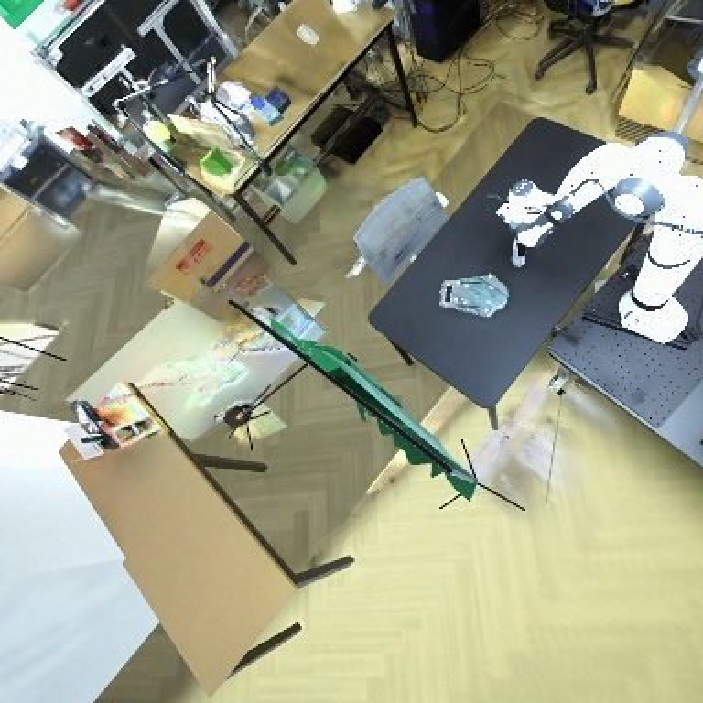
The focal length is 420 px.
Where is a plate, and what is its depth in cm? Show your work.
Location: (482, 293)
Edge pixels: (475, 276), (475, 314)
Apparent size = 314 - 276 = 38 px
True size ≈ 17.0 cm
Depth = focal length * true size / apparent size = 420 * 17.0 / 38 = 187.9 cm
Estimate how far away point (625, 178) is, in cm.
101.4
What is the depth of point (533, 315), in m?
1.712
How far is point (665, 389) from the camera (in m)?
1.491
